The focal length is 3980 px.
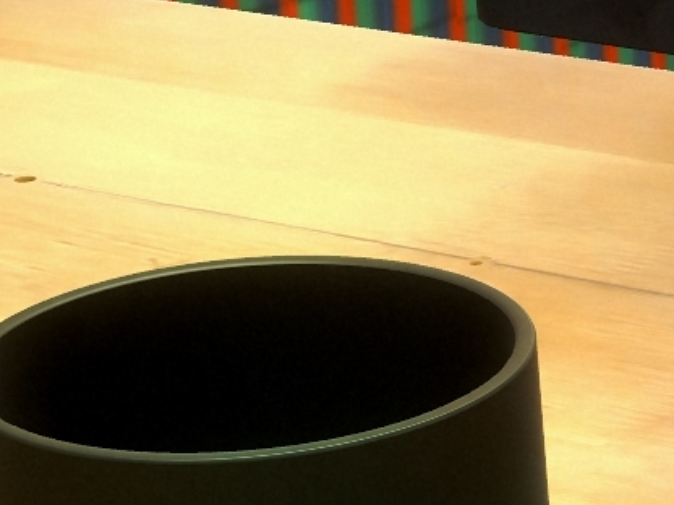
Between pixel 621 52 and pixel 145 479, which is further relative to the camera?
pixel 621 52

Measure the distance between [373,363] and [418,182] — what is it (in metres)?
0.285

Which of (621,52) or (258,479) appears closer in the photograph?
(258,479)

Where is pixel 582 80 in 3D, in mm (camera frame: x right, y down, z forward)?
(58, -41, 934)

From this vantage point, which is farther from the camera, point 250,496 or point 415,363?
point 415,363

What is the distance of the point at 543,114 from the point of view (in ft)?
2.973

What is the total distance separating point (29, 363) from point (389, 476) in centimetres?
7.4

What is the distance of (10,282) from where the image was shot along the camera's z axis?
806mm

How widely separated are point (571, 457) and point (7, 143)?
0.849ft

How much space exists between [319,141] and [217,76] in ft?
0.227

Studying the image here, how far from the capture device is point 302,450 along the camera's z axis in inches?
19.80

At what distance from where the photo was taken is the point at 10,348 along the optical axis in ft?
1.825

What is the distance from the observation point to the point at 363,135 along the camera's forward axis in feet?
2.946

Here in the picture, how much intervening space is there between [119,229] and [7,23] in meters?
0.198

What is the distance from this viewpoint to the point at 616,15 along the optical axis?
3.600ft

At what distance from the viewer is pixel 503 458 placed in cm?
52.2

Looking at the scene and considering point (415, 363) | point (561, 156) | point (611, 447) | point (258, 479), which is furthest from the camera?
point (561, 156)

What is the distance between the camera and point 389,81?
943mm

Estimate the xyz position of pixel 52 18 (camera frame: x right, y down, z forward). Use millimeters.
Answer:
(-73, -60, 1026)

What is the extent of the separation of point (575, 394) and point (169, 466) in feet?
0.736

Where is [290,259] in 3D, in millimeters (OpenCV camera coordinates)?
(-7, 1, 574)

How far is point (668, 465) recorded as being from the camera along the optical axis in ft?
2.230

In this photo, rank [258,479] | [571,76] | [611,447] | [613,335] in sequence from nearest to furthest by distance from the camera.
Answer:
[258,479]
[611,447]
[613,335]
[571,76]
